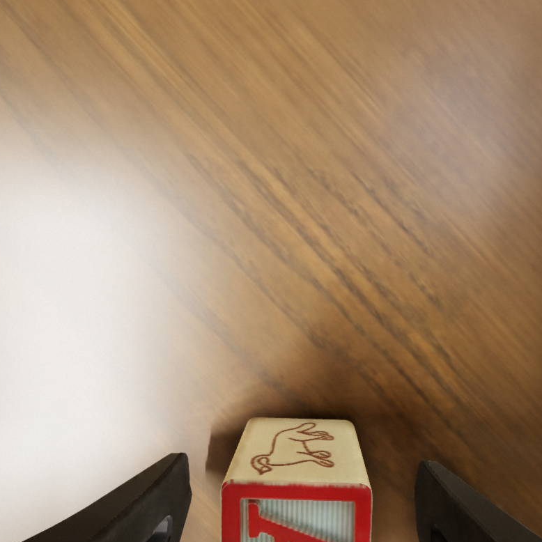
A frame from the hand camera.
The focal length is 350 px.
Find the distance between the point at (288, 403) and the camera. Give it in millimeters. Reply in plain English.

In this image, the depth of the point at (288, 403) is roughly 95 millimeters.

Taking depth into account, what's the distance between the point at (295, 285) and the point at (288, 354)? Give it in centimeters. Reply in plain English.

Between the point at (295, 285) and the point at (288, 354), the distance is 1.9 centimeters.

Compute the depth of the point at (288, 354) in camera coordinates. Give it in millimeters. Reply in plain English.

The point at (288, 354) appears at a camera distance of 95 millimeters.

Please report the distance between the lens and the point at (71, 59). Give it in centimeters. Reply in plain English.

Along the camera's viewing axis, the point at (71, 59) is 10.1 centimeters out.

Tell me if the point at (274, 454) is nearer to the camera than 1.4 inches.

no

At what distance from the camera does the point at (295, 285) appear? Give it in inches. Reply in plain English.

From where the picture was taken, the point at (295, 285) is about 3.7 inches away.

